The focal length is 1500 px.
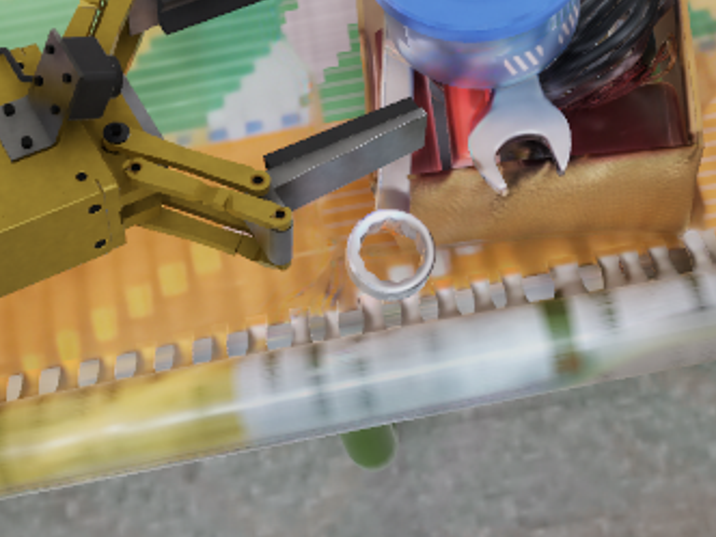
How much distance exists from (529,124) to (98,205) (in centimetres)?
19.2

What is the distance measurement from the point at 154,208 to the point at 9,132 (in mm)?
62

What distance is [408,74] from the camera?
670 mm

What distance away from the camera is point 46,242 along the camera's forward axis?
1.871 feet

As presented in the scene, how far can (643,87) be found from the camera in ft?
2.224

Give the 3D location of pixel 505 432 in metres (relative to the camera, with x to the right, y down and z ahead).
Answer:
(0.113, 0.125, 1.148)

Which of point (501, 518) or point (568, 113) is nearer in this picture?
point (568, 113)

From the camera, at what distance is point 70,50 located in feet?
1.843

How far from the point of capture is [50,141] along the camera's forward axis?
0.573 metres

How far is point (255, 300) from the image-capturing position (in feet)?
2.389

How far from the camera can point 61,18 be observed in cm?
81.7

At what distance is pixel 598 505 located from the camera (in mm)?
1116

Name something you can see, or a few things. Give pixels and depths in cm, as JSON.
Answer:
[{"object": "long silver ring spanner", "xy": [395, 199], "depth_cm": 63.8}, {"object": "large silver open-end spanner", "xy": [518, 108], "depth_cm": 65.0}]

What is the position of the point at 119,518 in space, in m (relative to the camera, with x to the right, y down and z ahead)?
(-0.180, 0.189, 1.159)

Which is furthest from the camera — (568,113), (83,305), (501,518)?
(501,518)

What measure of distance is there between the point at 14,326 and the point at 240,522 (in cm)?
44.3

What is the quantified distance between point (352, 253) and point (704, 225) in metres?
0.198
